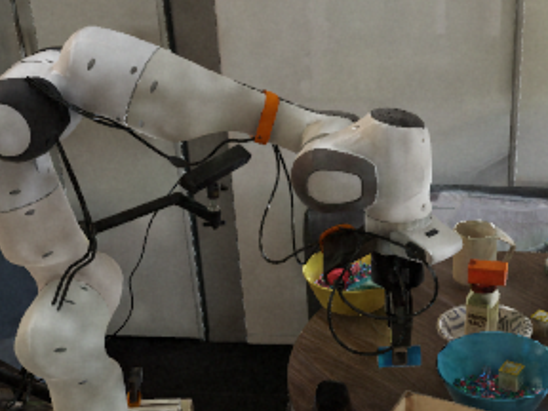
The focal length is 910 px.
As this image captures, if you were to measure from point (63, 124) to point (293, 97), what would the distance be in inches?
73.99

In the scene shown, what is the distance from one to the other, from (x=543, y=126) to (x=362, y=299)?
1576mm

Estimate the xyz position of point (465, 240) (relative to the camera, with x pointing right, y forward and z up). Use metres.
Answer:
(0.337, 1.580, -0.062)

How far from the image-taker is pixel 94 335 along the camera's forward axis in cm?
130.4

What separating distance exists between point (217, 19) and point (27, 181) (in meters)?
1.783

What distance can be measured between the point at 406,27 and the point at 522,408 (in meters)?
1.810

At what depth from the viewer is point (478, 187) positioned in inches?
110.28

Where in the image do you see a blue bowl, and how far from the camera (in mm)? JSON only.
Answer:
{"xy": [465, 352], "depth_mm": 1348}

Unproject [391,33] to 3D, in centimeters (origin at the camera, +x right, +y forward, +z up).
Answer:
(36.7, 284.1, 53.7)

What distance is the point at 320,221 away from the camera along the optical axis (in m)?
2.792

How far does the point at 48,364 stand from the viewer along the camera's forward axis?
4.130 feet

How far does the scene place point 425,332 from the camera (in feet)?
4.904

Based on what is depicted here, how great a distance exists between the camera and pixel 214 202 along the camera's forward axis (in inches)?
70.09

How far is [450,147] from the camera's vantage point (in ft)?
9.684

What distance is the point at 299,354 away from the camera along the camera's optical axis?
1462mm
